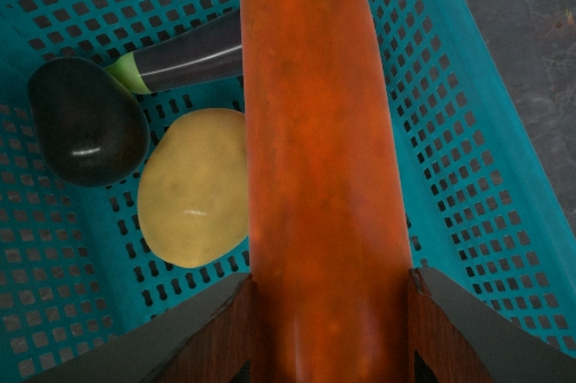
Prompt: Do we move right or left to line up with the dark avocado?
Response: left

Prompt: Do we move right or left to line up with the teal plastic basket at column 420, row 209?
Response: right

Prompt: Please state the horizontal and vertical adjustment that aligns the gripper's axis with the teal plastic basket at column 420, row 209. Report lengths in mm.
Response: right by 44, then down by 103

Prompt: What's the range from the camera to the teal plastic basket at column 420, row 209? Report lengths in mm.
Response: 355

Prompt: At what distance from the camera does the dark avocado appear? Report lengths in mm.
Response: 299

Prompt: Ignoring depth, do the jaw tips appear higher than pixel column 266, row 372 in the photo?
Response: yes

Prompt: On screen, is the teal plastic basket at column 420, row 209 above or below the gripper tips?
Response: above

